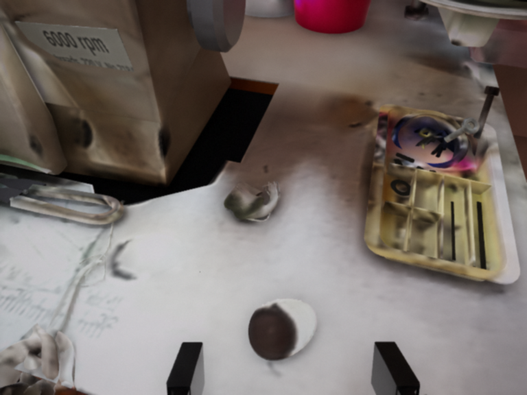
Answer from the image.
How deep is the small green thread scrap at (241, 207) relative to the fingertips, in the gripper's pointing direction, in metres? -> 0.106 m.
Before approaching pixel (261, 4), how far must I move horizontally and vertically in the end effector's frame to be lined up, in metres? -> Left by 0.011 m, up by 0.214 m.
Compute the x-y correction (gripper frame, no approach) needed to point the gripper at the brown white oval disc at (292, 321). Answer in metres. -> Right by 0.005 m, down by 0.013 m.
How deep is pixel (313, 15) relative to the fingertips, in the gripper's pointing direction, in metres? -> 0.326 m.
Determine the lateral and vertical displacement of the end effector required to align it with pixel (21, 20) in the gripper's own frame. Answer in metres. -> Left by 0.139 m, up by 0.136 m.
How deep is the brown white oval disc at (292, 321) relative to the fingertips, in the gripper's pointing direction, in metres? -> 0.047 m.
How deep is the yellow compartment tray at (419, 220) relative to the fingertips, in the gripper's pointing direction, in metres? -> 0.101 m.
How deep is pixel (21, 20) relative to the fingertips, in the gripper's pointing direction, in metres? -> 0.098 m.
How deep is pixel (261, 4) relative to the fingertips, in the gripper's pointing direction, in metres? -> 0.367 m.
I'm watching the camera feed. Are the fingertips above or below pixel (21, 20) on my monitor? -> Below.
